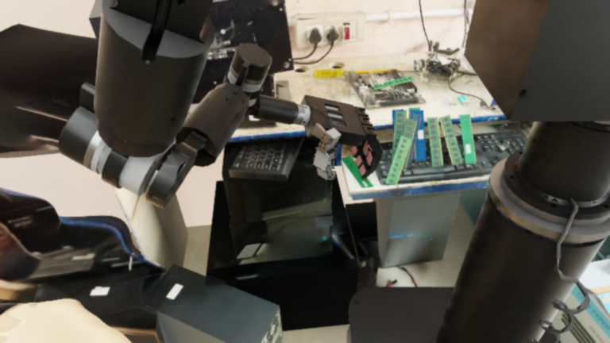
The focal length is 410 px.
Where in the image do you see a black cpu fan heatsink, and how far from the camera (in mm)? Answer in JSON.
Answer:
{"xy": [440, 73], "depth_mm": 1239}

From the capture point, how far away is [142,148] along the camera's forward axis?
0.50m

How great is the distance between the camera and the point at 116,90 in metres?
0.42

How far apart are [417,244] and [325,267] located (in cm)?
50.7

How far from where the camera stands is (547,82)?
398mm

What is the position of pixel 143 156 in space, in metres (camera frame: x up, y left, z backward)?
(0.019, 0.204, -0.515)

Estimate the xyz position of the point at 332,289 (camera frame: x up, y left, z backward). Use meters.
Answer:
(-0.395, -0.092, -1.363)

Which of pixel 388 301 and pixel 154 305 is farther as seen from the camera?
pixel 154 305

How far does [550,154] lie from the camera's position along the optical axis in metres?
0.52

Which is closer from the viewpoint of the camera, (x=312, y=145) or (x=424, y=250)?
(x=312, y=145)

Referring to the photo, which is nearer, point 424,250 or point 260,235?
point 260,235

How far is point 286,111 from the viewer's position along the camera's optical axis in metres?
0.85

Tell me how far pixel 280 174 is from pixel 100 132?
59.1 centimetres

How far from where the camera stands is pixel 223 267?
132.1 cm

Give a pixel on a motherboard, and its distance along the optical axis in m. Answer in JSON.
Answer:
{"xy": [372, 99], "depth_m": 1.157}

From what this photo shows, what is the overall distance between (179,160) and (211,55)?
1.441ft

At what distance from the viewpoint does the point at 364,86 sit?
1.18 meters

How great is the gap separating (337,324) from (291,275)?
35.9 centimetres

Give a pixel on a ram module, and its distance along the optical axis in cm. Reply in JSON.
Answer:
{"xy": [433, 124], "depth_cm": 108.3}

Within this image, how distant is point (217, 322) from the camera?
1184 mm
